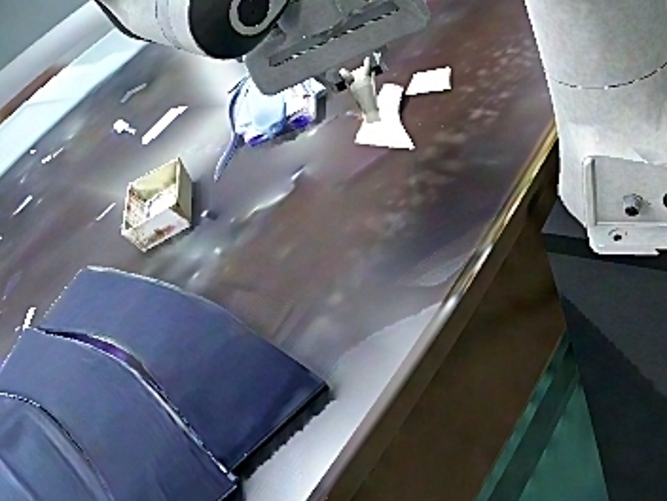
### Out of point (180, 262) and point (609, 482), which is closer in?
point (180, 262)

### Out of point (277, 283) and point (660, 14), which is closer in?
point (660, 14)

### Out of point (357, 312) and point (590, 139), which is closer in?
point (590, 139)

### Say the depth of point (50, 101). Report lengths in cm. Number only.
199

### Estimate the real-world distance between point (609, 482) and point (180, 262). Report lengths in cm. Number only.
80

